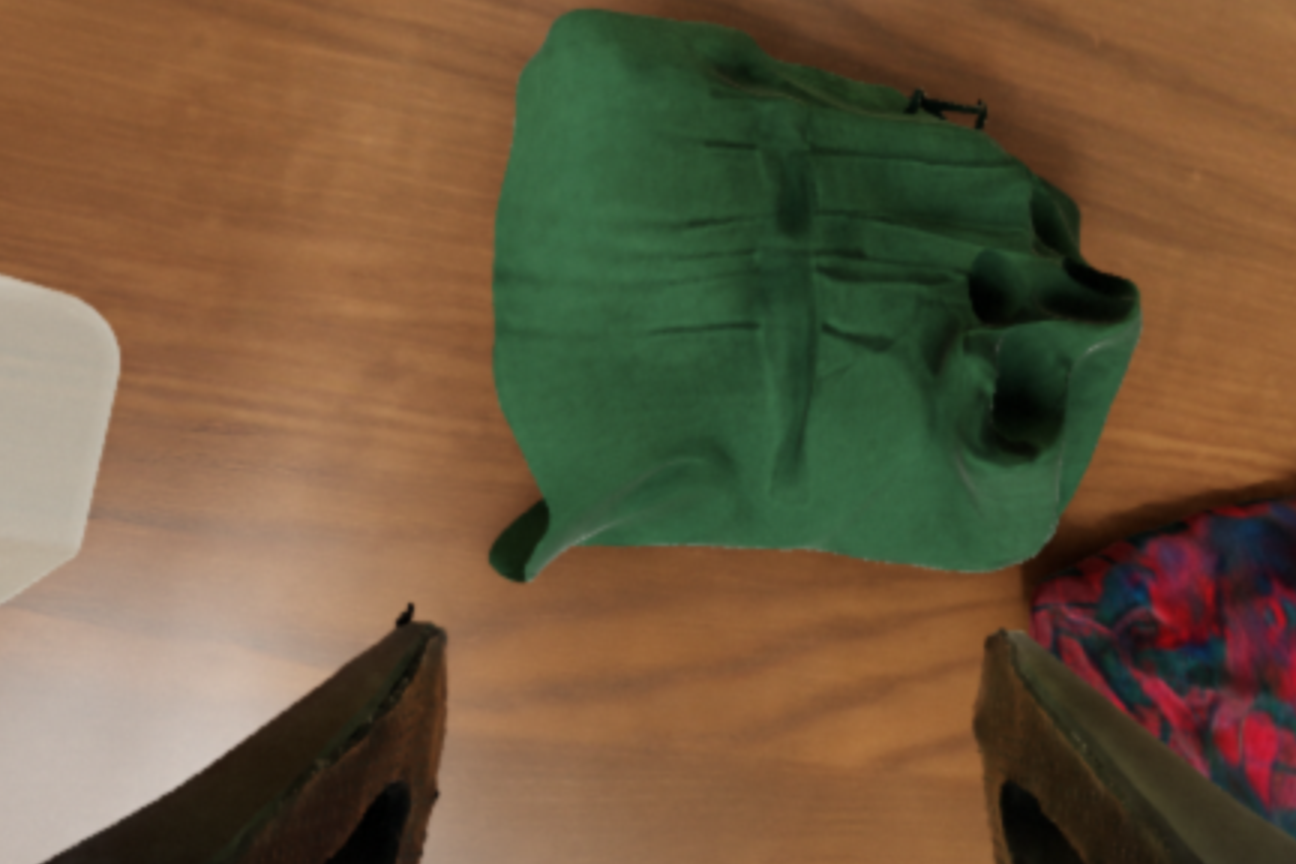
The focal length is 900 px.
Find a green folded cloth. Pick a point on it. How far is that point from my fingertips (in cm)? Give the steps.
Where the fingertips would meet: at (714, 675), depth ≈ 9.7 cm
Green folded cloth: at (814, 337), depth ≈ 23.9 cm
Ahead = object depth − fingertip depth = 23.9 − 9.7 = 14.2 cm
Right of the fingertips ≈ 2.3 cm
Down from the fingertips ≈ -3.5 cm
Total distance = √(ahead² + right² + down²) = √(14.2² + 2.3² + (-3.5)²) = 14.8 cm
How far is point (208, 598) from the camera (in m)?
0.25
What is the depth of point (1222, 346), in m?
0.32
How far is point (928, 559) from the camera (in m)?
0.26
